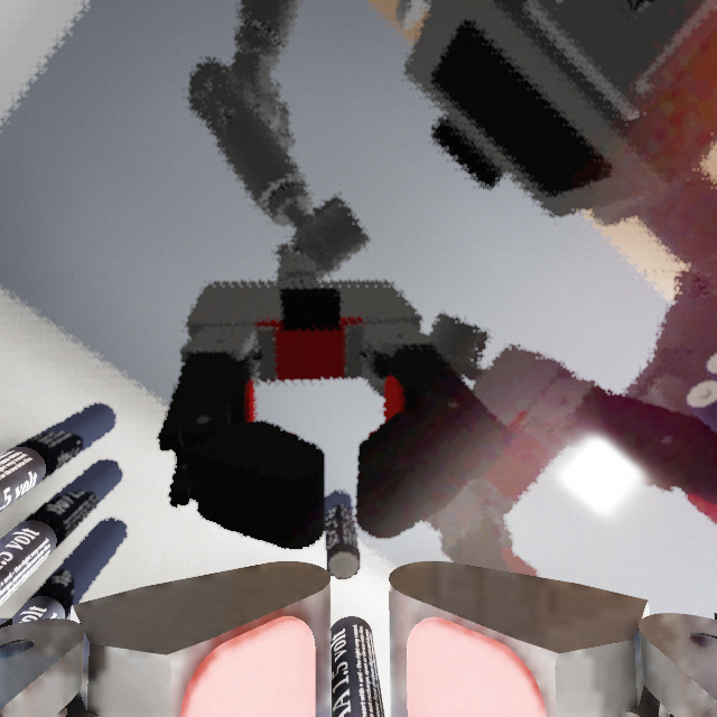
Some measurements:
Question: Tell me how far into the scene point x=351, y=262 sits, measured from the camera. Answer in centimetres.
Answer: 14 centimetres

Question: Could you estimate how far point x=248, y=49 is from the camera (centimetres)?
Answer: 12 centimetres

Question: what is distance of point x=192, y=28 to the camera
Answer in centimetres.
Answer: 12 centimetres

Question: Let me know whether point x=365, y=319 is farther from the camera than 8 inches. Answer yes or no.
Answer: no

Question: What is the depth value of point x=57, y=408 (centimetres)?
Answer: 14 centimetres

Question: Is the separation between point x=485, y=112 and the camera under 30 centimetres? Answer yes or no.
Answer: yes

